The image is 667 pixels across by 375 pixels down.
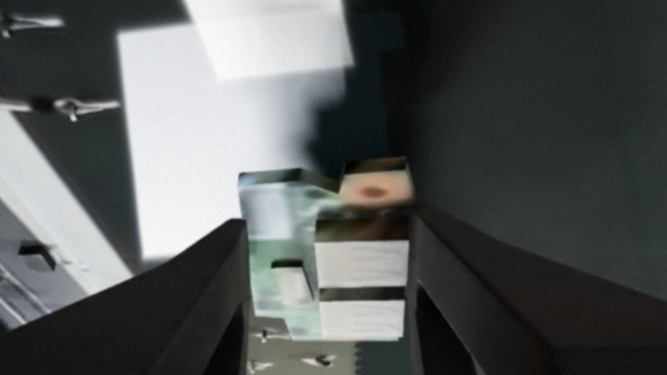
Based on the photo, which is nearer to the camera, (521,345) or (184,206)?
(521,345)

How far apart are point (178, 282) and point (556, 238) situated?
98mm

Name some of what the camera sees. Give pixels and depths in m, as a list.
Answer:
- small green usb board (332, 242): 0.141 m

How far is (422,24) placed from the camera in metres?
0.137

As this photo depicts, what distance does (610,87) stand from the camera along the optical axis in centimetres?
14.7

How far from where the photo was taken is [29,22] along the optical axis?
0.448 ft

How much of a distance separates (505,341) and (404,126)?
0.241 ft

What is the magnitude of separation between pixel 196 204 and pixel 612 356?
0.367ft

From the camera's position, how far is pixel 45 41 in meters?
0.140

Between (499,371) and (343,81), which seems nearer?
(499,371)

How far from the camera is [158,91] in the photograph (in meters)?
0.148

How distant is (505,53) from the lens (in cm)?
14.1

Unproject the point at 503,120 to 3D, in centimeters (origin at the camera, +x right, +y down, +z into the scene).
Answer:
(2.8, -1.1, 15.4)

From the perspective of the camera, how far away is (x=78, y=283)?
0.215 metres

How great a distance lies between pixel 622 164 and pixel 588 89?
2.1 centimetres

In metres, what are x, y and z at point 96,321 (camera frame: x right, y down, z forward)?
(-0.023, 0.013, 0.089)

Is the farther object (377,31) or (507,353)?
(377,31)

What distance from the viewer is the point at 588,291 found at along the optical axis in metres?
0.090
